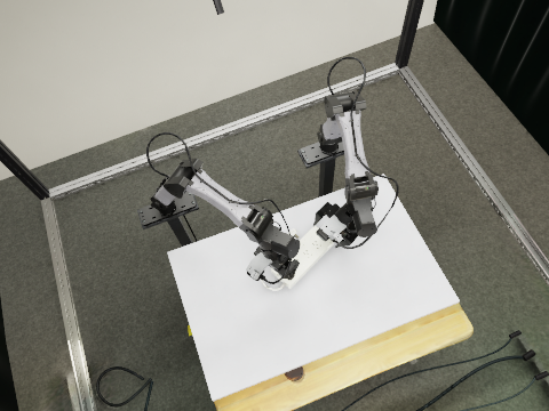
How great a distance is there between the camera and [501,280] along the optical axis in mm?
2169

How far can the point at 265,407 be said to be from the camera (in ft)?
4.723

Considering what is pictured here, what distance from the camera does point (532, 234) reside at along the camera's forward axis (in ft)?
7.402

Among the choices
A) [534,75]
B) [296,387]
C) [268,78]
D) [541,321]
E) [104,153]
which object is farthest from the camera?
[268,78]

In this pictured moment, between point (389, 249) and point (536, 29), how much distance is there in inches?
51.55

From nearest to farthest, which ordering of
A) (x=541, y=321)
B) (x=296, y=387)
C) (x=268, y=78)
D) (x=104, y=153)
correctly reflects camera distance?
(x=296, y=387) → (x=541, y=321) → (x=104, y=153) → (x=268, y=78)

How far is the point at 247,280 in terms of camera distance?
1598mm

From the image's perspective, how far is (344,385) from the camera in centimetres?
145.7

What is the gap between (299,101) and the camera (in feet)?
8.606

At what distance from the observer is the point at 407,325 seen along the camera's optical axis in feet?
5.008

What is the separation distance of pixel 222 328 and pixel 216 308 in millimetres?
65

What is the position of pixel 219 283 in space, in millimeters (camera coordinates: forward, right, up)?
(1597, -182, -256)

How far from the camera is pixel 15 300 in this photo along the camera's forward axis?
7.358 feet

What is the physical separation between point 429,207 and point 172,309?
1279 millimetres

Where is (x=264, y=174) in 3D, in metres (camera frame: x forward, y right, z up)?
(2.479, -0.051, 0.159)

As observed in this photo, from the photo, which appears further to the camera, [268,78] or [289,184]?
[268,78]

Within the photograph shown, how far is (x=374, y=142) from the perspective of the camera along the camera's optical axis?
2.527 metres

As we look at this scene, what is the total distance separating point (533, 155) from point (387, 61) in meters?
0.896

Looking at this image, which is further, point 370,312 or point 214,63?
point 214,63

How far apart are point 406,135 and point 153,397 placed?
1.725 metres

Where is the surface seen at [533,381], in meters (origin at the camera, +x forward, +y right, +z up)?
(1.973, 1.000, -0.684)

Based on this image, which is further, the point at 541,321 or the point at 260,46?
the point at 260,46

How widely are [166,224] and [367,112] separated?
1.195m
